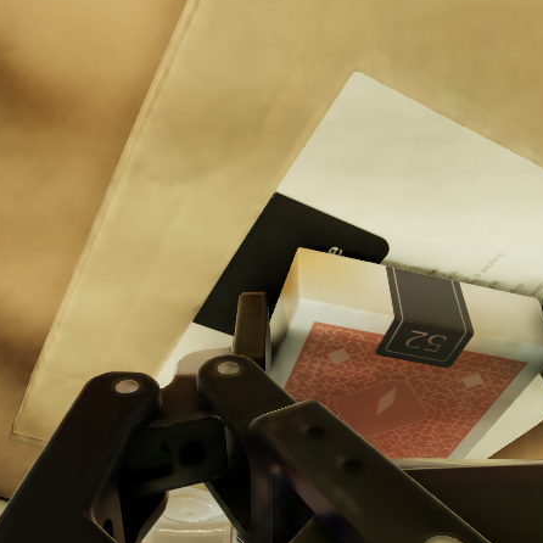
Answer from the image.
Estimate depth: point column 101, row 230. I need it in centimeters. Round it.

Approx. 16 cm

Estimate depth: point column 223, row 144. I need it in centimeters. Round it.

Approx. 14 cm

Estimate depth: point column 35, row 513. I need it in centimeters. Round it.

Approx. 8 cm

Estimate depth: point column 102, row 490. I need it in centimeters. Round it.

Approx. 9 cm

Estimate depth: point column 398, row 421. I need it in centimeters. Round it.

Approx. 17 cm

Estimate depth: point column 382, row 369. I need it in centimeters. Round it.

Approx. 16 cm

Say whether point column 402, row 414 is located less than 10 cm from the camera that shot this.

No

